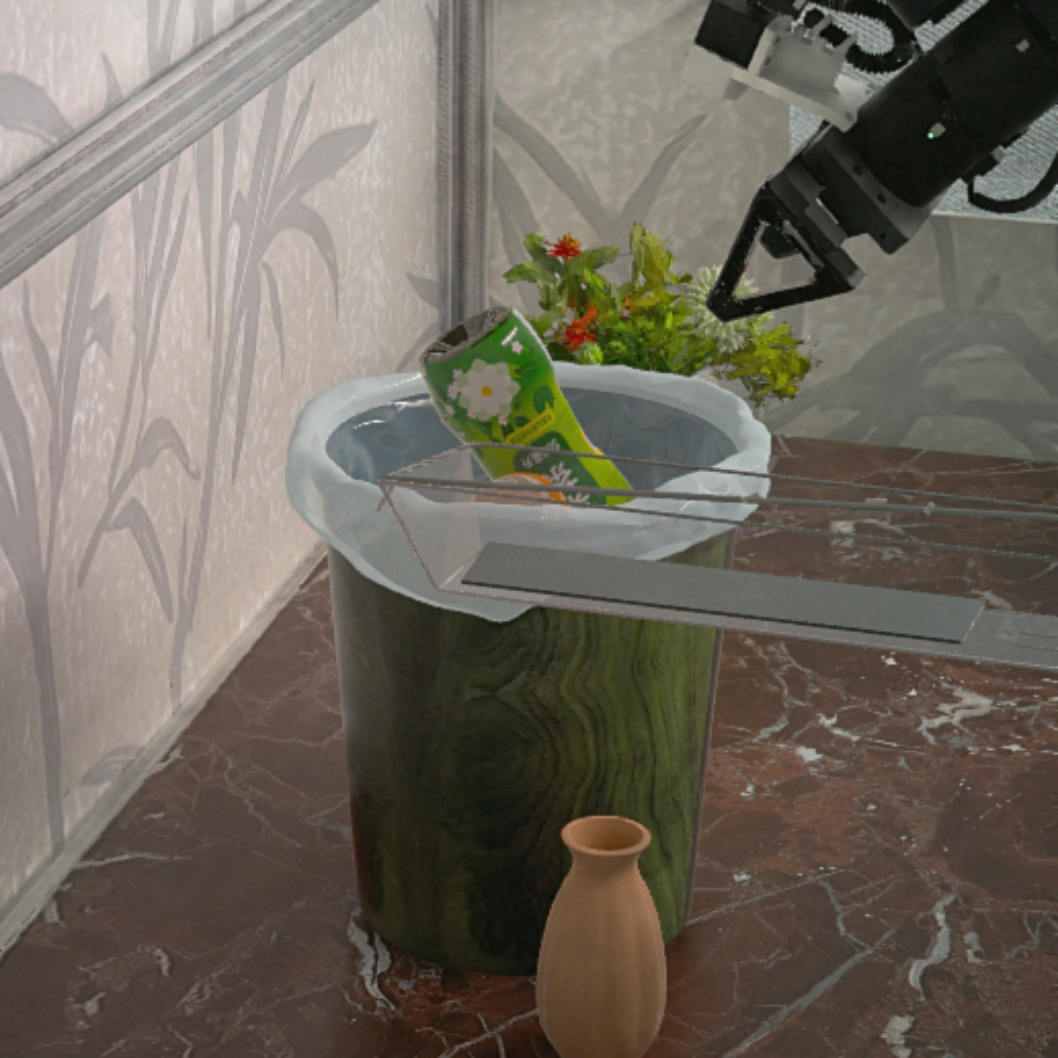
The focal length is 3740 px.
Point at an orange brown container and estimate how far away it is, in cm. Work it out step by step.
Location: (583, 1011)
Opposite edges: (543, 937), (662, 937)
Apparent size = 662 - 543 = 119 px
Actual size ≈ 5.9 cm
Depth = focal length × actual size / apparent size = 3740 × 5.9 / 119 = 185.4 cm
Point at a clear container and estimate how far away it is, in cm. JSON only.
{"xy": [698, 560], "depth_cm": 151.9}
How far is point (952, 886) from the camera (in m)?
2.058
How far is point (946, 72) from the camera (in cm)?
176.7
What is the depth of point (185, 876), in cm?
207.4
